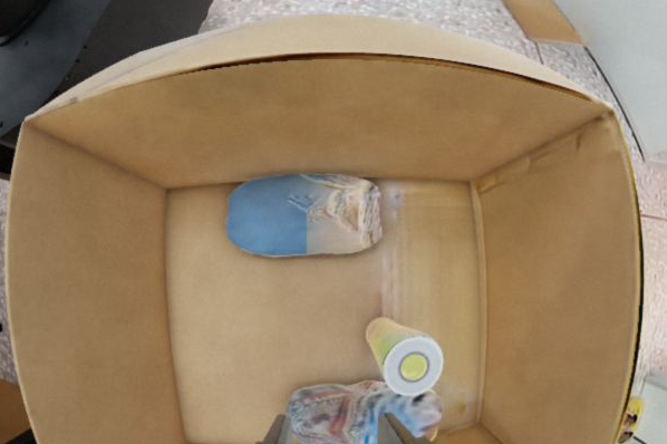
How far does the hand have to reach forward to get level with the green orange cylinder? Report lengths in centimeters. Format: JSON Answer: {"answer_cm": 16.3}
The surface at (x=59, y=296) and the surface at (x=139, y=177), which one is more close to the robot fingers? Format: JSON Answer: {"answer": "surface at (x=59, y=296)"}
How far do the arm's fingertips sit from the surface at (x=228, y=395)? Report lengths in centimeters. Format: JSON Answer: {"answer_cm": 36.1}
The green orange cylinder left of the gripper? Format: JSON Answer: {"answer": false}
